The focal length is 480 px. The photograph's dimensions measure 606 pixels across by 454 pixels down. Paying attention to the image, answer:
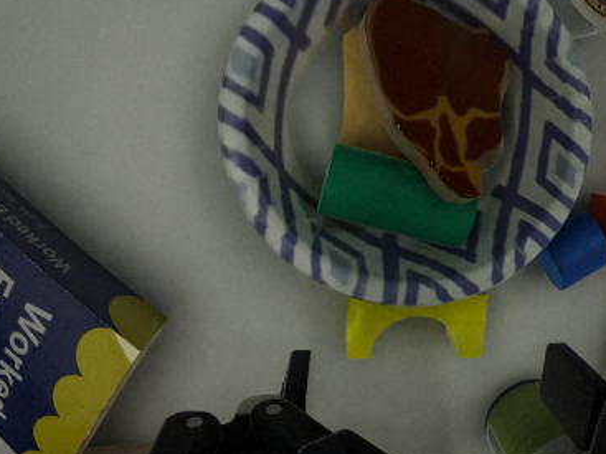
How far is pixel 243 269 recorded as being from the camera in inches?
8.94

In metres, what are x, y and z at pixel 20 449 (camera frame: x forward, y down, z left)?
(0.206, 0.112, 0.155)

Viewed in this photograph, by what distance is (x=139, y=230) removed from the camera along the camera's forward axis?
8.97 inches

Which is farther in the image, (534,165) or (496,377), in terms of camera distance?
(496,377)

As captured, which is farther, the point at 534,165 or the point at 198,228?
the point at 198,228

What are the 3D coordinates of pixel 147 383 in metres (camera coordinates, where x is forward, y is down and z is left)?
(0.241, 0.083, 0.086)

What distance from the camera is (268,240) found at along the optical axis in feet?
0.608

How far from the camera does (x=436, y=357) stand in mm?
227

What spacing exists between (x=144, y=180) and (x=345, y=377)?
0.458ft

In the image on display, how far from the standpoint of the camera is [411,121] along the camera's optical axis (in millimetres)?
171

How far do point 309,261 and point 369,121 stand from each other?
6.6 centimetres

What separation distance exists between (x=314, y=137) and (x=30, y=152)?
15.0 centimetres

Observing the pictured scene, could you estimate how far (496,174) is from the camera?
20.7cm

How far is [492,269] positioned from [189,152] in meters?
0.145

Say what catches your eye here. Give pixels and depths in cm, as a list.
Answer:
- yellow arch block (364, 319): 19.5 cm
- toy food (446, 65): 17.7 cm

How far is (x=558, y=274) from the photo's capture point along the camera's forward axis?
0.191 m

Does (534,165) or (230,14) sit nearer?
(534,165)

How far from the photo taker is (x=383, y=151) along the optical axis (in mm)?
202
